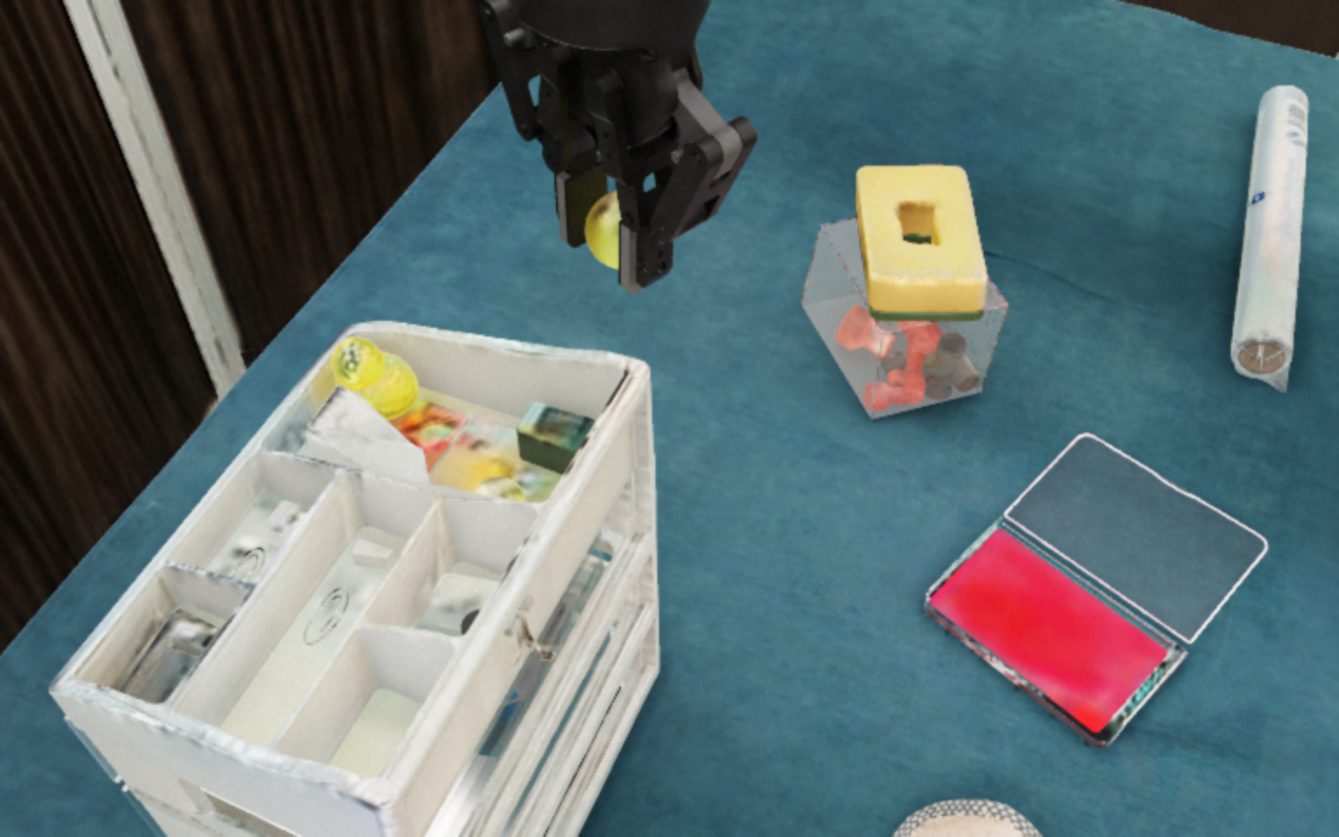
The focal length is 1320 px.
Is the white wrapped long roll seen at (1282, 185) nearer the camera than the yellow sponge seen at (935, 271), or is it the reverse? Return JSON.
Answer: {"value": "yellow sponge"}
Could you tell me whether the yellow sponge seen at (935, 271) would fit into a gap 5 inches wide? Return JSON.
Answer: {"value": true}
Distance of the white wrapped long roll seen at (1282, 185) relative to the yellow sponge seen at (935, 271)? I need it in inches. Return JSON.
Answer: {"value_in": 13.8}
